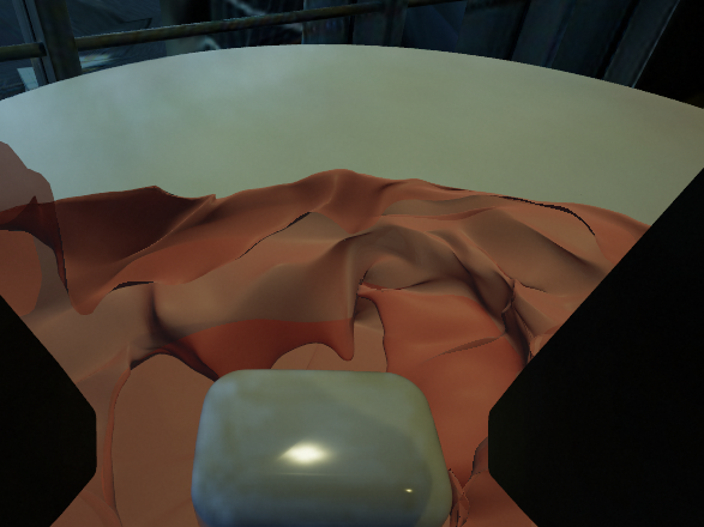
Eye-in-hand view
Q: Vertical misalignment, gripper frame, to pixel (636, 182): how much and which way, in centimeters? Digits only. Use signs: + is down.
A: -9.2
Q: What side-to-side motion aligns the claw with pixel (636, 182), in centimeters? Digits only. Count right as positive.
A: 29.8
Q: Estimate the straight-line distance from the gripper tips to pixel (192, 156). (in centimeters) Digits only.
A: 36.0
